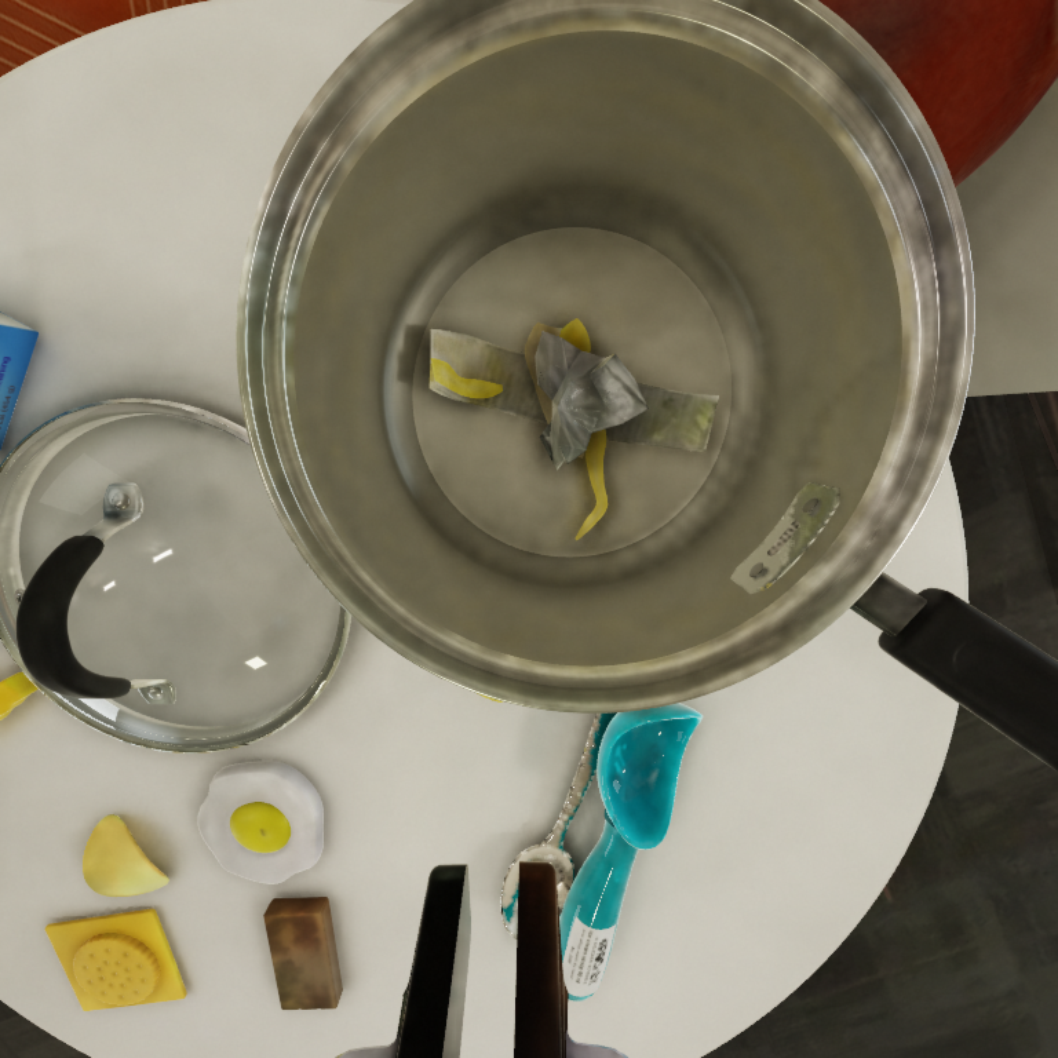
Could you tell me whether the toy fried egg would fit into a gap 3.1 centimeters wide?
no
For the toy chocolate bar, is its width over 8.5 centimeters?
no
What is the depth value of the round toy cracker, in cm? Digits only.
27.4
